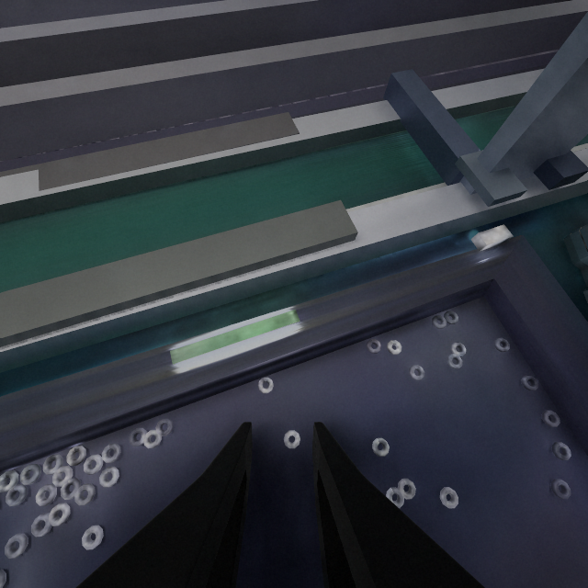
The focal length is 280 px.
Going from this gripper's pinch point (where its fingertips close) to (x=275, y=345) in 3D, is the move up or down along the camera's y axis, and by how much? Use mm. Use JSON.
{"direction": "up", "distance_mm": 31}

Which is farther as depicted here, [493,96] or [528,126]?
[493,96]

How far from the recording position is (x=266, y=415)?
0.111 meters

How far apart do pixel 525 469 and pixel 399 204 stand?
12.4cm

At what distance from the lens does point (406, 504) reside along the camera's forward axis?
0.101 m

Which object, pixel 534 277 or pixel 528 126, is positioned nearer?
pixel 528 126

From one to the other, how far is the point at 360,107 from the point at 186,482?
0.694 ft

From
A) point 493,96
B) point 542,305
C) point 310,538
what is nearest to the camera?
point 310,538

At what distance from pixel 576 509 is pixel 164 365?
0.540 feet

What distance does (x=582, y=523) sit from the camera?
0.332 feet

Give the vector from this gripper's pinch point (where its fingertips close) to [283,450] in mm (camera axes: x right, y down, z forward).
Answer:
(0, 9, 5)

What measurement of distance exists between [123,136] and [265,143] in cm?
12.7

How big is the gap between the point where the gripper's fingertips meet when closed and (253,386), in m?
0.023

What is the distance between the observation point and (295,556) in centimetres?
9.5

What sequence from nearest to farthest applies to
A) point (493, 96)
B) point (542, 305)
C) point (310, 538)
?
point (310, 538) < point (542, 305) < point (493, 96)

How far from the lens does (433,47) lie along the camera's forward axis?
22.6 cm

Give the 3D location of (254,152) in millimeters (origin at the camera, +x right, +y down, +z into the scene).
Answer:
(-22, -78, 152)

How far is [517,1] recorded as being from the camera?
289 mm

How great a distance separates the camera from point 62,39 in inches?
7.96

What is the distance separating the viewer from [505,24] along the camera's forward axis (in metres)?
0.229

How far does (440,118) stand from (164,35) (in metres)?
0.224

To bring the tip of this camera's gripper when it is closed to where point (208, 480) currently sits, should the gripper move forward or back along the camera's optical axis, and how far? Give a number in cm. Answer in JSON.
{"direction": "back", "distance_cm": 3.8}

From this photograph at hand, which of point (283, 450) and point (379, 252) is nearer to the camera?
point (283, 450)

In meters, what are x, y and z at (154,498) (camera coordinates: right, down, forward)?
(-0.050, 0.074, 0.099)

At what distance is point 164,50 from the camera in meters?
0.228

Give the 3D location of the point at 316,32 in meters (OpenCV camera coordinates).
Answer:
(0.021, -0.239, 0.253)

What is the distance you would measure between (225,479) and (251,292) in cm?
8.3
